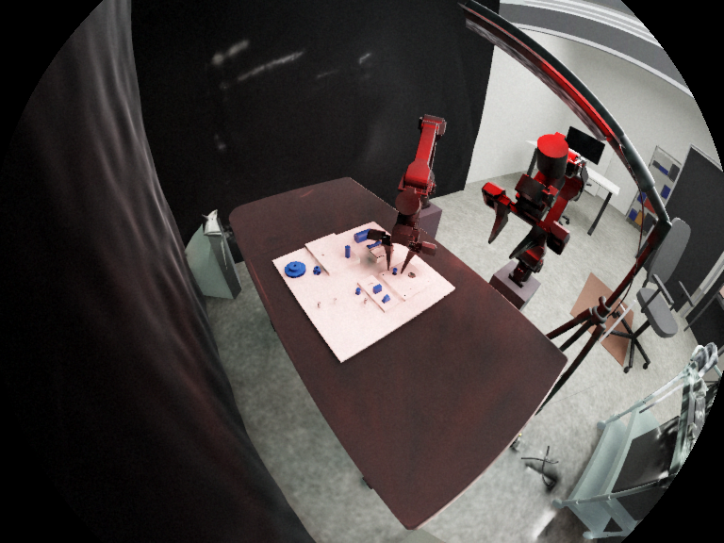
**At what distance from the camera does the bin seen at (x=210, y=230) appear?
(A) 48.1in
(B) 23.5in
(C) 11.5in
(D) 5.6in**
A

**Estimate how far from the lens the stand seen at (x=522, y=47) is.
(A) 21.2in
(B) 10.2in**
B

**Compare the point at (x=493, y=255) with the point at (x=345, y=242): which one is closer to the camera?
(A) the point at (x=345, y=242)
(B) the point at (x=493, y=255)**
A

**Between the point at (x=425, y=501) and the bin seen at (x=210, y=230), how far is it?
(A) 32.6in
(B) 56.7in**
B

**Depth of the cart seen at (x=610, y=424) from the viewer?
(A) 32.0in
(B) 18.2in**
A

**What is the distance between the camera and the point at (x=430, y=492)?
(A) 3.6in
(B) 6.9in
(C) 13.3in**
C

